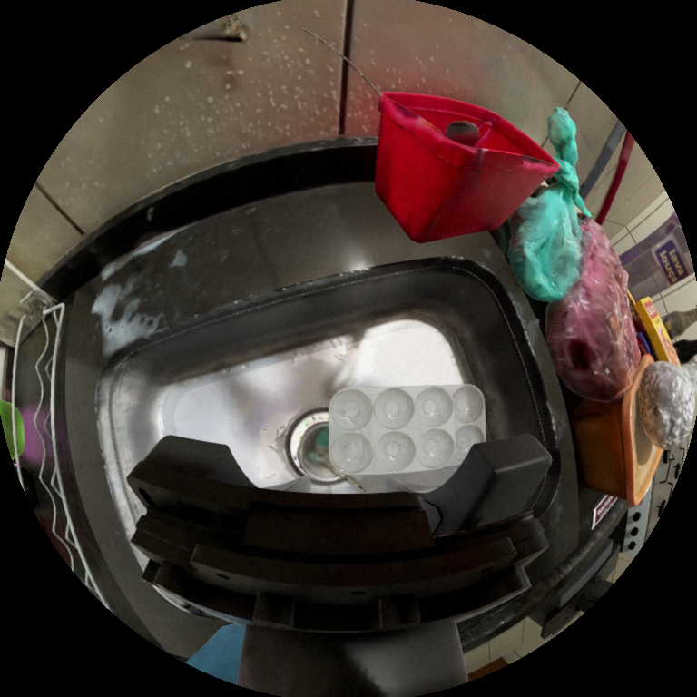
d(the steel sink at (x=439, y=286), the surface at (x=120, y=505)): 17.8 inches
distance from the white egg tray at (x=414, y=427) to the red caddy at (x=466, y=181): 10.0 inches
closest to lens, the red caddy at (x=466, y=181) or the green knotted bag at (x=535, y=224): the red caddy
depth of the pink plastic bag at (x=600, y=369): 5.2 inches
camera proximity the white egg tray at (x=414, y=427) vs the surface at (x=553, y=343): the surface at (x=553, y=343)
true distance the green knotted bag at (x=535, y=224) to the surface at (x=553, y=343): 5.0 inches
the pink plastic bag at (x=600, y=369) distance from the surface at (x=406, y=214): 9.1 inches
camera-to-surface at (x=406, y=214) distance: 8.0 inches
